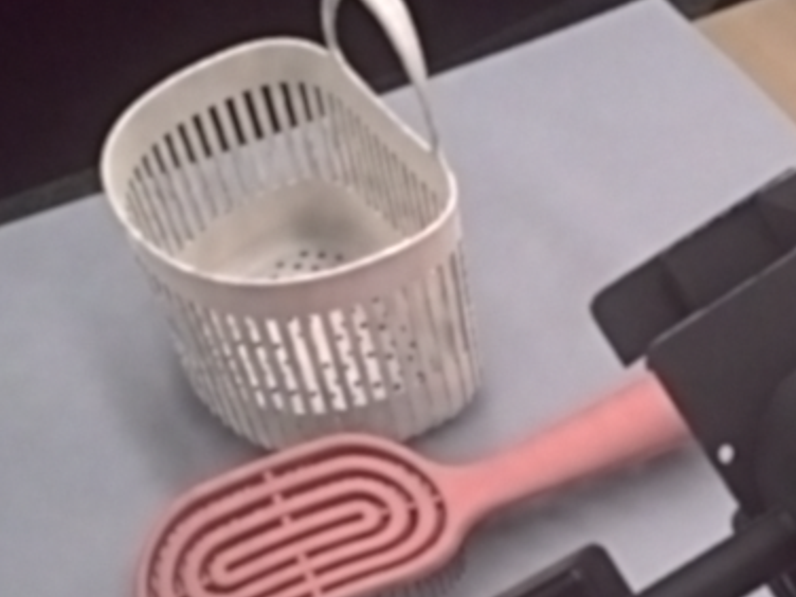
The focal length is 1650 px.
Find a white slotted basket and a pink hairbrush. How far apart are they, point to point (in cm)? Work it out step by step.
White slotted basket: at (413, 267), depth ≈ 59.9 cm
Pink hairbrush: at (324, 566), depth ≈ 57.5 cm
Gap across the image ≈ 10.9 cm
Depth gap = 59.9 - 57.5 = 2.4 cm
Total distance = √(gap across the image² + depth gap²) = √(10.9² + 2.4²) = 11.2 cm
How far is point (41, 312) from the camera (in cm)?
74.2
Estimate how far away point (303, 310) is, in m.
0.59
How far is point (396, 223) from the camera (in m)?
0.70
